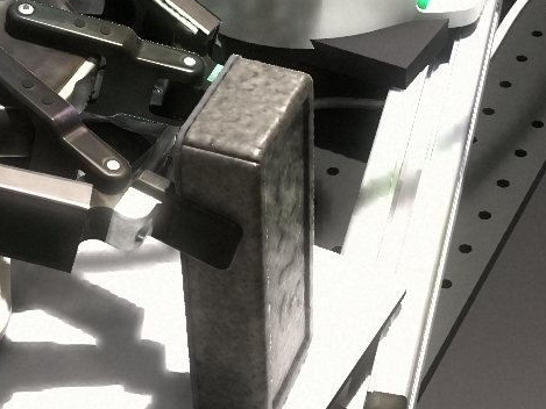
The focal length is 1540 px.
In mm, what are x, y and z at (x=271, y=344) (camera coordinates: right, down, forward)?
(0, 48, 524)

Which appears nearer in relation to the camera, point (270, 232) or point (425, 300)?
point (270, 232)

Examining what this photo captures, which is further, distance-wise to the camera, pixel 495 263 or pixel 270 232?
pixel 495 263

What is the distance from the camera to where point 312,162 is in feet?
1.686

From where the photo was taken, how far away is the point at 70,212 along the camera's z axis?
0.457 metres

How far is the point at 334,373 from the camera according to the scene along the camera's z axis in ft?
1.857

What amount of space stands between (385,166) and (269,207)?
0.639 ft

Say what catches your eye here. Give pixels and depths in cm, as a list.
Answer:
- grey rectangular block (247,357): 51.6 cm

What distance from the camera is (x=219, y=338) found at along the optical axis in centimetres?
51.5

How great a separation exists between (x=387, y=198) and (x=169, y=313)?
11.8cm

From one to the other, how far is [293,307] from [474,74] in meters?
0.226

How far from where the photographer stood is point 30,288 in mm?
603

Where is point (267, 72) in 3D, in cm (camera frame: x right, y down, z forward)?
(-0.2, -4.2, 48.9)

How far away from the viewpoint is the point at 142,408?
0.556 meters

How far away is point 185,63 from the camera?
0.514 m

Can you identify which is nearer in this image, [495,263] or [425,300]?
[425,300]

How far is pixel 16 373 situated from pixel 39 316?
0.097 feet

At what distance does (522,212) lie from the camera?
0.721 meters
